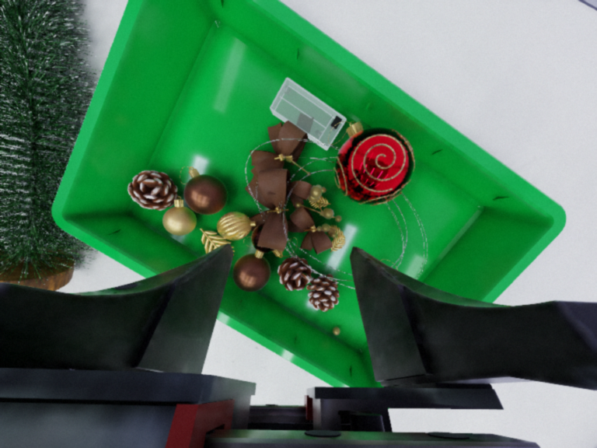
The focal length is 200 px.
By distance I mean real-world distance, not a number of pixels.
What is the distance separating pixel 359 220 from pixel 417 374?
6.32 inches

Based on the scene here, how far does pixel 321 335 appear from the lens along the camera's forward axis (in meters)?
0.240

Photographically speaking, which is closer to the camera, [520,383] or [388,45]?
[388,45]

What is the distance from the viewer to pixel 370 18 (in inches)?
7.55

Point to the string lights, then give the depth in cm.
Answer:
(302,103), 18.3 cm

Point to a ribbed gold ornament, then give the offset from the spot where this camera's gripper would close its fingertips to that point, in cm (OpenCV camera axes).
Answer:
(232, 222), offset (-6.0, -1.5, 5.4)

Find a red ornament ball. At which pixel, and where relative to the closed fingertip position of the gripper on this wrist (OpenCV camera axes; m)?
[380,167], offset (0.064, -0.054, 0.003)

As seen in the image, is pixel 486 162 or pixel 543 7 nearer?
pixel 486 162

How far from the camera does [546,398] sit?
26.6 cm

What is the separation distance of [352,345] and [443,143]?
23.8cm

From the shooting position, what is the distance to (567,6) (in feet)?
0.602

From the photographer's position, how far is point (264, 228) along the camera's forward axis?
0.188 meters

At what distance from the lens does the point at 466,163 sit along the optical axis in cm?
16.2

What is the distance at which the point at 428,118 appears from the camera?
0.492 ft

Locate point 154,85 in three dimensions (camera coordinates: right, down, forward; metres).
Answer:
(-0.127, -0.122, 0.178)

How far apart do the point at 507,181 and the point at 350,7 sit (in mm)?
209

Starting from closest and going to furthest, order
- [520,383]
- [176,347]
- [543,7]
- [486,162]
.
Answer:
1. [176,347]
2. [486,162]
3. [543,7]
4. [520,383]

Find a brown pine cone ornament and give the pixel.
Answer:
(162,194)

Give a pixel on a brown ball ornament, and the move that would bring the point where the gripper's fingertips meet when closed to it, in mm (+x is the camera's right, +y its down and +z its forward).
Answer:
(200,199), offset (-85, -36, 39)

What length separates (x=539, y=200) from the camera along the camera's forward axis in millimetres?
158

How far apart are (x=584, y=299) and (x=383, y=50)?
0.363 metres

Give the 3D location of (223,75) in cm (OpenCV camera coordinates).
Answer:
(-7.3, -14.6, 19.7)
